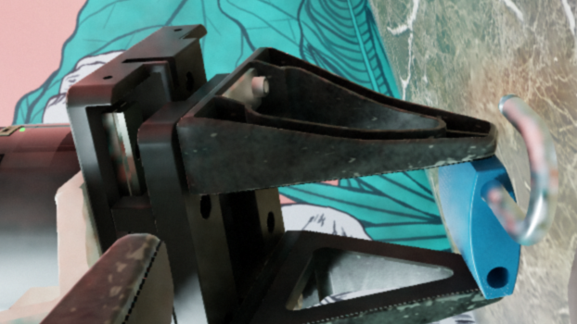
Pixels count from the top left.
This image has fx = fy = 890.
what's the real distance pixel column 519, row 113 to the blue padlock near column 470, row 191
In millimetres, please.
approx. 34 millimeters
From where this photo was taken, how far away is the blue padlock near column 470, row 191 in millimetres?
approx. 222 millimeters
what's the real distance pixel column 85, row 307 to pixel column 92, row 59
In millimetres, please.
approx. 744 millimeters
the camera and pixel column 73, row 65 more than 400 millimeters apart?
yes
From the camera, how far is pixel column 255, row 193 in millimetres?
approx. 272 millimeters
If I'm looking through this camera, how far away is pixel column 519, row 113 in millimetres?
approx. 195 millimeters
